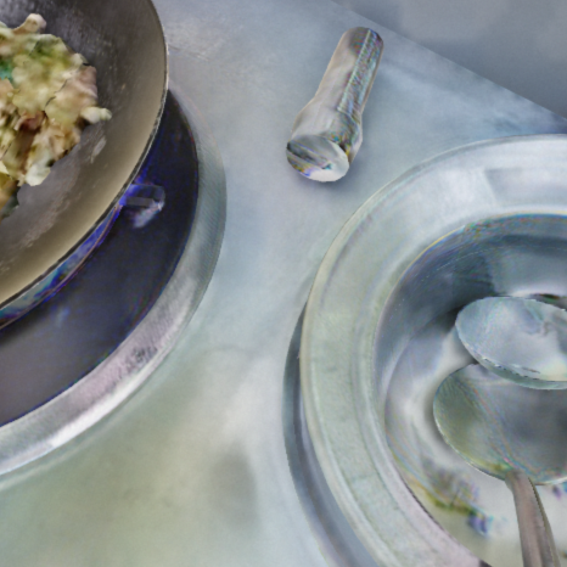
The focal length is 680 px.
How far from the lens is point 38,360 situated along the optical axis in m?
0.424

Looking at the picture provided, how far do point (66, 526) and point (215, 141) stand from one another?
0.998 ft

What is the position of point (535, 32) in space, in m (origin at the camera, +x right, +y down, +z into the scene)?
(0.193, -0.192, 0.513)

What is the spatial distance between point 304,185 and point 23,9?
26.7 cm

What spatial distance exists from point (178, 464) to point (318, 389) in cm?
11.5

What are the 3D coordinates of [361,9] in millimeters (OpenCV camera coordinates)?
(73, -256, 618)

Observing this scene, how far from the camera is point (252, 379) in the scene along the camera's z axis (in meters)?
0.461

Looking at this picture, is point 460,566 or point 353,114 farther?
point 353,114

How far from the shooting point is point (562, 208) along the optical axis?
1.491ft

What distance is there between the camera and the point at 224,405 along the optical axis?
453 millimetres

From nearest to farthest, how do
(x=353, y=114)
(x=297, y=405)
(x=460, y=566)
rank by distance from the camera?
(x=460, y=566), (x=297, y=405), (x=353, y=114)

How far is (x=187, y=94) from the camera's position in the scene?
0.586 meters

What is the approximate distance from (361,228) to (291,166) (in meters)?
0.138

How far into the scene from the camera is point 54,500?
42.9 cm

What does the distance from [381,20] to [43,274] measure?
1.341 feet

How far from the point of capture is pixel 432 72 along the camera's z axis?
58.7 cm

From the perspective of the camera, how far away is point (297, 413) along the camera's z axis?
0.441 meters

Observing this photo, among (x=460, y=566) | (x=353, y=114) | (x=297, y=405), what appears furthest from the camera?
(x=353, y=114)

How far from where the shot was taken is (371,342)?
1.380ft

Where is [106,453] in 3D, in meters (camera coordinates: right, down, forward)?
(-0.112, 0.106, 0.441)

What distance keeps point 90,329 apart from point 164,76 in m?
0.167

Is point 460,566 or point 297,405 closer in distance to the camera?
point 460,566
